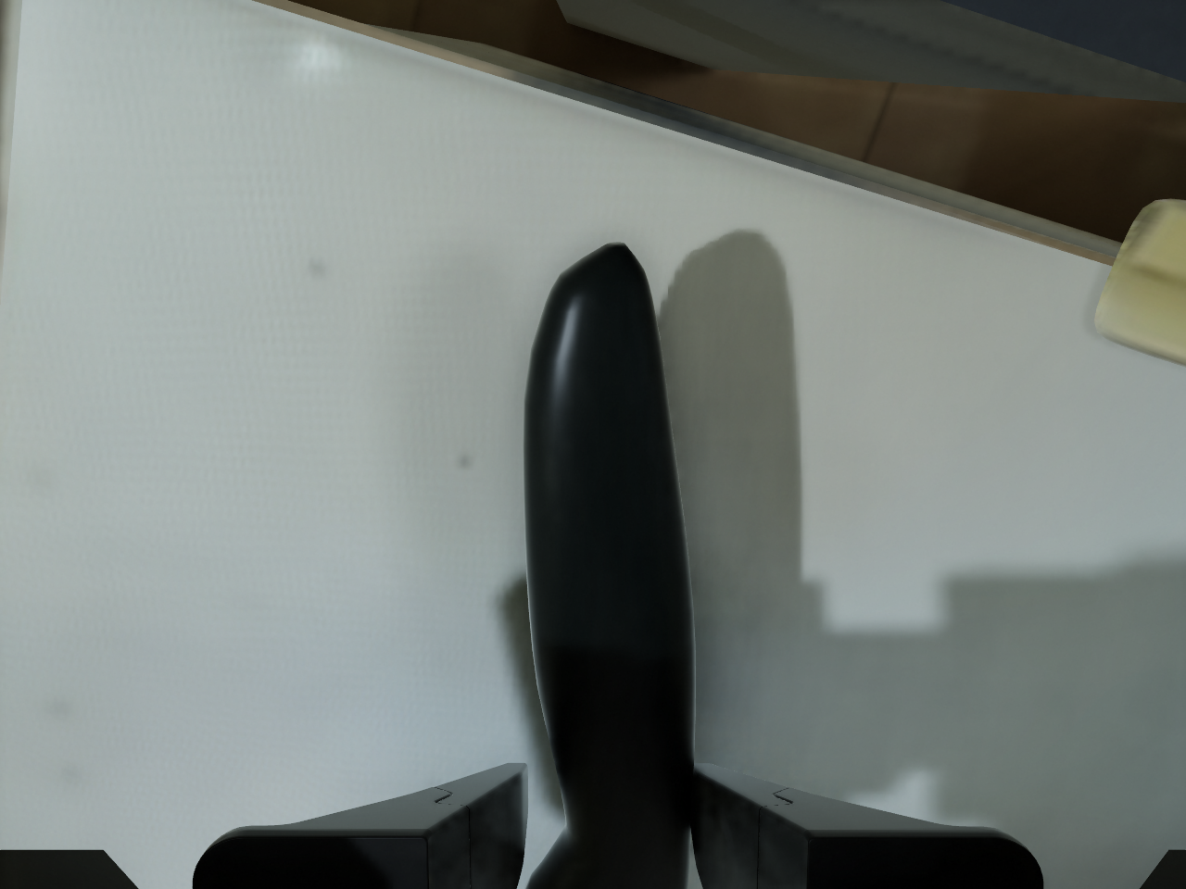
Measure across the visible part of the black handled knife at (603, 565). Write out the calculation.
True size ≈ 2.7 cm
Opposite edges: (526, 565), (689, 565)
Size in the image = 689 − 526 = 163 px
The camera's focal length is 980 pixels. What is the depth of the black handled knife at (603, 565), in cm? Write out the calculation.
Distance from the camera = focal length × true size ÷ size in the image = 980 × 2.7 ÷ 163 = 16.2 cm
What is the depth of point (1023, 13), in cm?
16.5
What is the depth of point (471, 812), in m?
0.140
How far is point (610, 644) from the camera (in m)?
0.163
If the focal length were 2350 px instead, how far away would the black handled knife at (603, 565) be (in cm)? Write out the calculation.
Distance from the camera = focal length × true size ÷ size in the image = 2350 × 2.7 ÷ 163 = 38.9 cm
